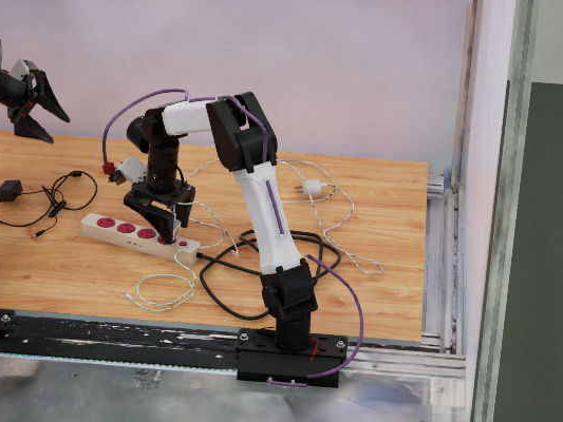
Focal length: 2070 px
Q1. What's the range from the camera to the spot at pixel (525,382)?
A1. 5.07 m

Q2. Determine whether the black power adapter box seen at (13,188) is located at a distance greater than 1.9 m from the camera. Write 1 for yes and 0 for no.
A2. 1

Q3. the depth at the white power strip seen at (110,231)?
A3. 4.06 m

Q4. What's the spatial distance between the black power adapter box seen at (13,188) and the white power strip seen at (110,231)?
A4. 0.26 m

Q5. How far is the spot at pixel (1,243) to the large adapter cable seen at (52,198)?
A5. 0.17 m

